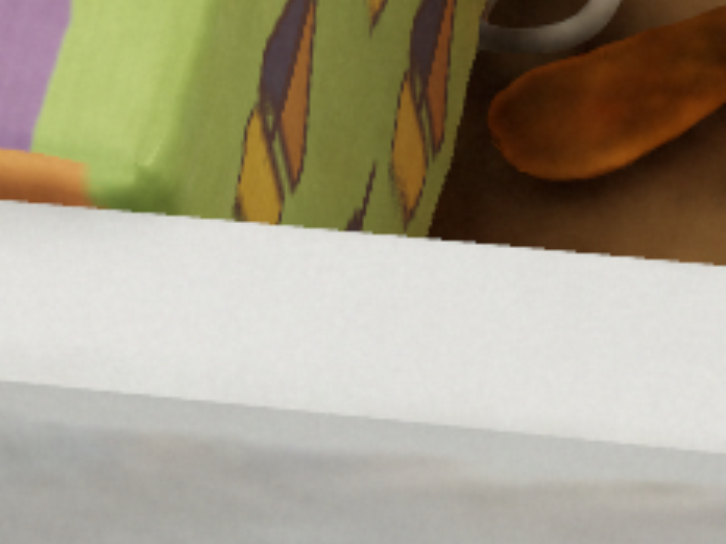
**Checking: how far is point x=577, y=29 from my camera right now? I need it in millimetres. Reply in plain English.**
Depth: 416 millimeters.

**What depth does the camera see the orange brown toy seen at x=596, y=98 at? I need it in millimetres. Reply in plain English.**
411 millimeters or so.

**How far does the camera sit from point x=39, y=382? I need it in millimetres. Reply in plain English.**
Point x=39, y=382 sits about 313 millimeters away.

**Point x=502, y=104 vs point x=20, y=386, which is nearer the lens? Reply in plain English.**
point x=20, y=386

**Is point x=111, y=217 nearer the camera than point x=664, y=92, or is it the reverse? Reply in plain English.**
Point x=111, y=217 is closest.

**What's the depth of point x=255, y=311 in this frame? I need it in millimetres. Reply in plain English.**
Its depth is about 313 millimeters.

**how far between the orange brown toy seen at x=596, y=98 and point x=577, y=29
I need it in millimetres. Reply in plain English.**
About 8 millimeters.

